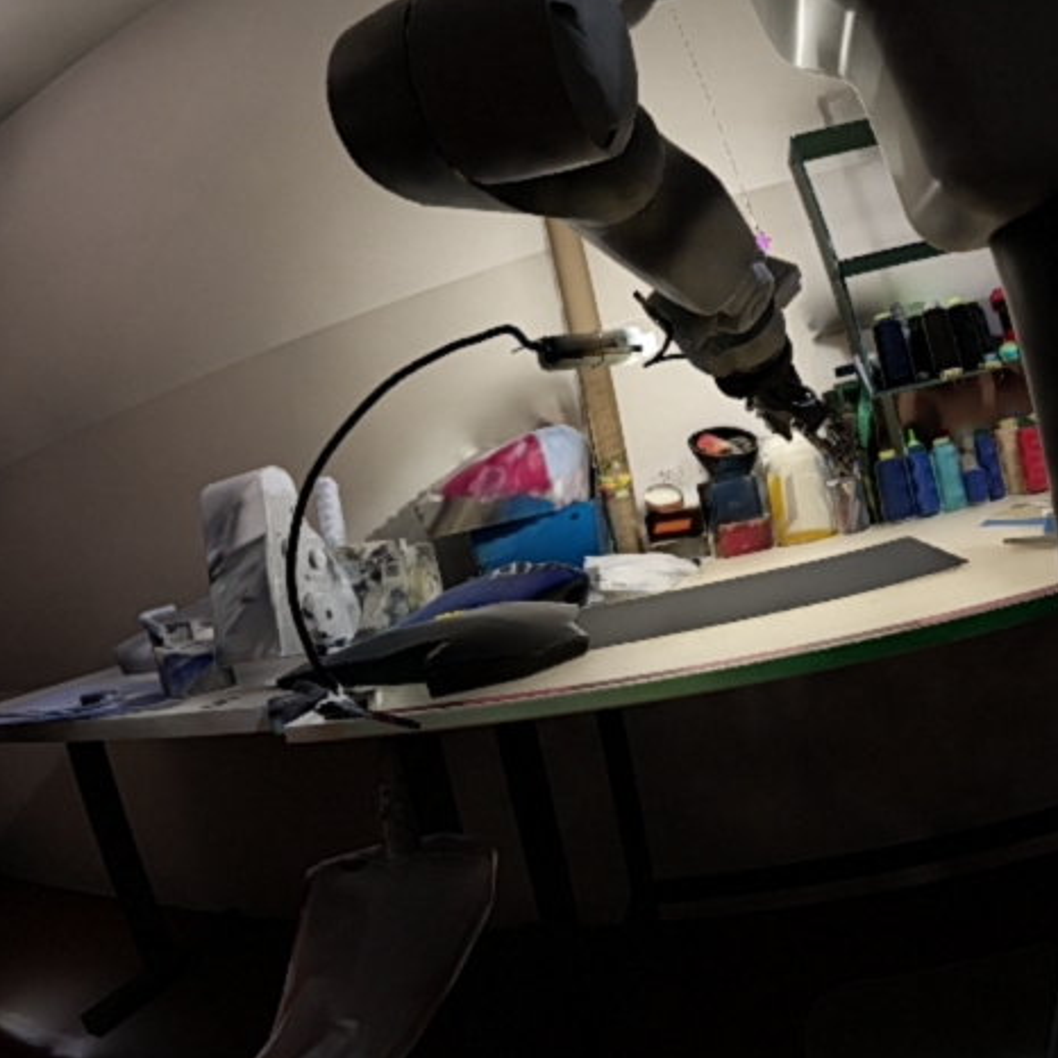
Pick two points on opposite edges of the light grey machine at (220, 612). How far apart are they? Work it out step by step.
True span ≈ 29.6 cm
Endpoints: (213, 483), (225, 689)
Span in the image = √((225 − 213)² + (689 − 483)²) = 206 px
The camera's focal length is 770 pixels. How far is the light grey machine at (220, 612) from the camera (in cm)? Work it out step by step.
Distance from the camera = focal length × true span / span in the image = 770 × 29.6 / 206 = 110.6 cm
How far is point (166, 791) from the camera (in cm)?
184.2
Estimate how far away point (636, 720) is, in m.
1.383
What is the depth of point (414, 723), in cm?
66.3
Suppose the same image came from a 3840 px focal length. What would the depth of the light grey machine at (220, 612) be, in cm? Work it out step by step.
Distance from the camera = focal length × true span / span in the image = 3840 × 29.6 / 206 = 551.8 cm
